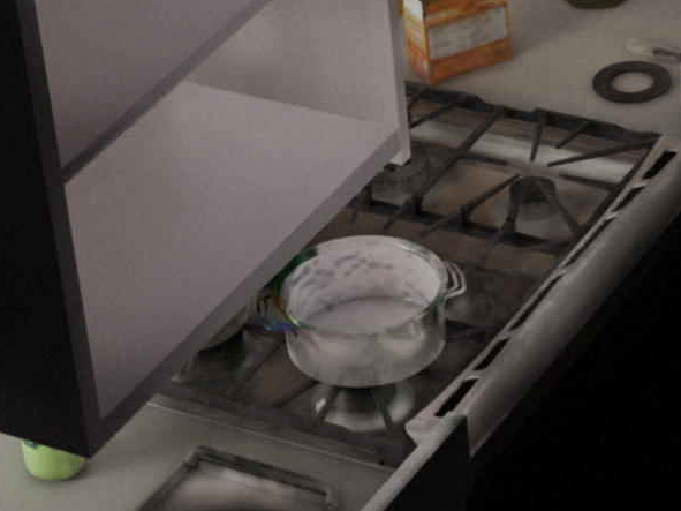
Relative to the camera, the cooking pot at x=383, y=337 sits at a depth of 4.07 metres.
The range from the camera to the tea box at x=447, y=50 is 4.81 metres.
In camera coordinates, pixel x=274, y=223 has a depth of 3.51 metres.
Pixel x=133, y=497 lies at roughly 4.04 metres from the camera.
